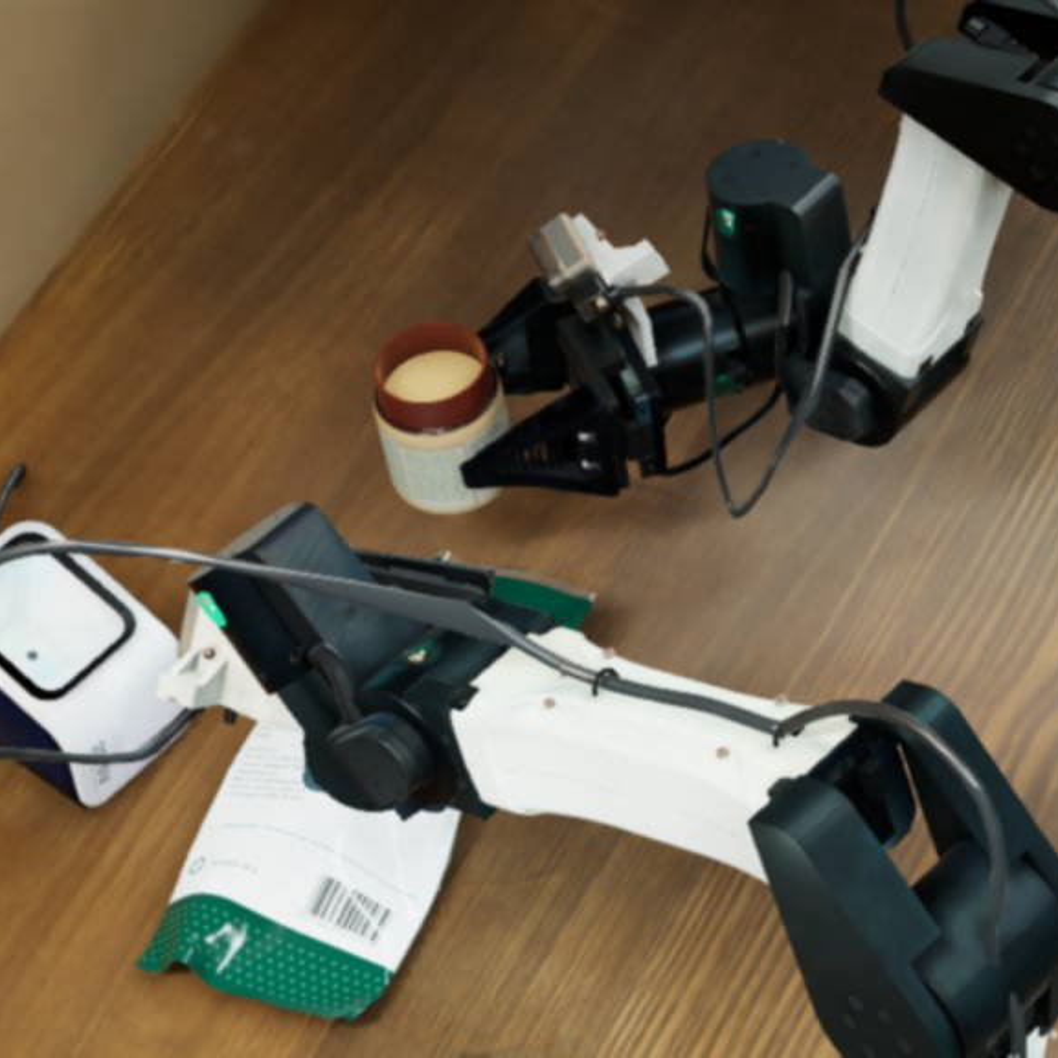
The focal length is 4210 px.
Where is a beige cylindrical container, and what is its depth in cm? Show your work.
Location: (460, 386)
Edges: (419, 325), (466, 512)
Size in pixels = √((466 − 419)² + (512 − 325)²) = 193 px
Actual size ≈ 10.0 cm
Distance = focal length × actual size / size in pixels = 4210 × 10.0 / 193 = 218.1 cm
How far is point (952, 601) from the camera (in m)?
2.24
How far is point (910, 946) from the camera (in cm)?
151.0
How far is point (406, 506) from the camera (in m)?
2.29
